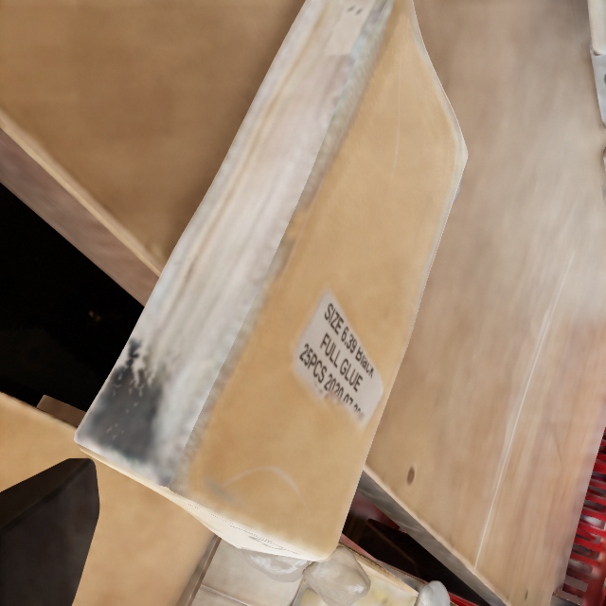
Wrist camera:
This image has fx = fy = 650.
### Checking: how far is the spot at pixel (186,484) from the spot at pixel (329,49), in millimeters?
around 140 mm

### What depth does the camera see the spot at pixel (231,268) at, in millimeters?
around 175 mm

### Which of the spot at pixel (243,401) and the spot at pixel (351,434) is at the front, depth-wise?
the spot at pixel (243,401)

### The spot at pixel (186,484) — depth, in millimeters?
around 150 mm

### From where this photo was taken, how far away is the spot at pixel (223,243), in millimeters?
around 182 mm

### Estimate the camera's range to the spot at pixel (329,49). Measure in millimeters.
around 206 mm

### Quick one: depth of the spot at pixel (269,179), in millimeters?
around 187 mm

